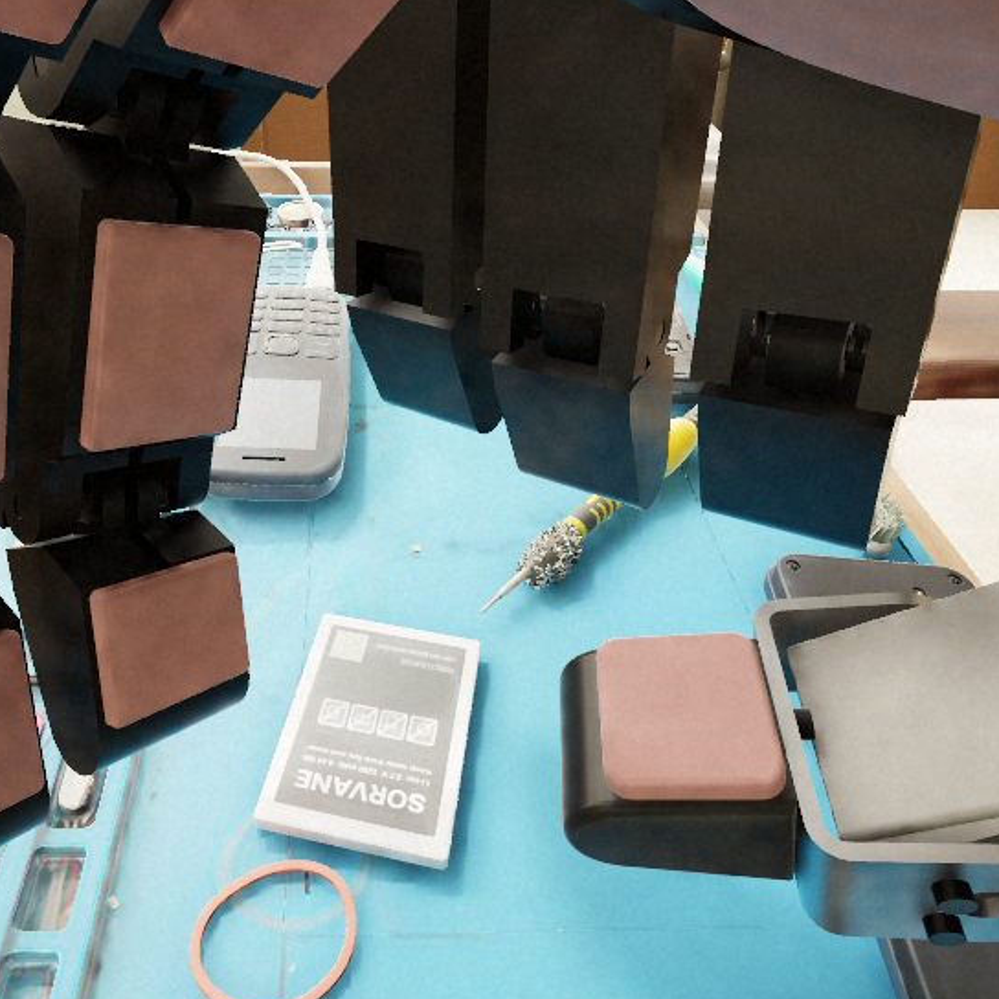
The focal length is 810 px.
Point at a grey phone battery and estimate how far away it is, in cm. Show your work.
Pixel: (338, 757)
Opposite edges: (349, 848), (393, 626)
Apparent span = √((393 - 349)² + (848 - 626)²) = 226 px
Real span ≈ 5.4 cm
Distance = focal length · real span / apparent span = 810 · 5.4 / 226 = 19.4 cm
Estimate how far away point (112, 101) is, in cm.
9.9
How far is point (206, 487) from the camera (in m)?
0.13
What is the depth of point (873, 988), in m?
0.15
